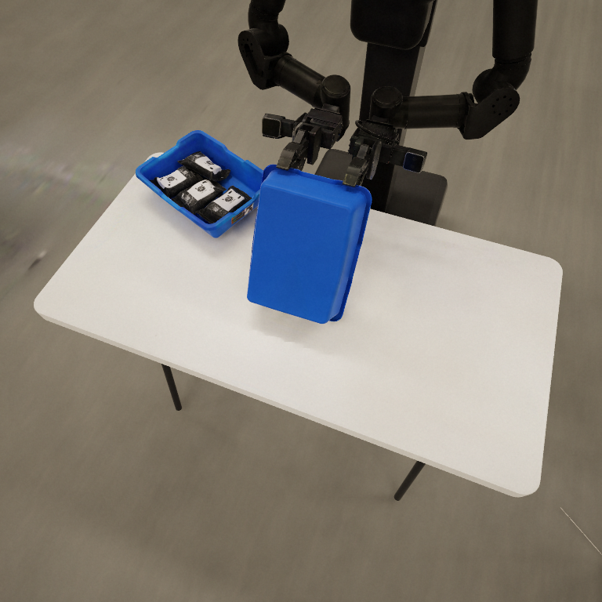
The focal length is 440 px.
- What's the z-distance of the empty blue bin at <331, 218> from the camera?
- 85.2 cm
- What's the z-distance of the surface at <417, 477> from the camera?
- 156.7 cm
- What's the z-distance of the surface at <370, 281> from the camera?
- 109.7 cm
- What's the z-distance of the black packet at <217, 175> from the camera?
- 124.8 cm
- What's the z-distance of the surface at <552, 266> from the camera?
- 111.0 cm
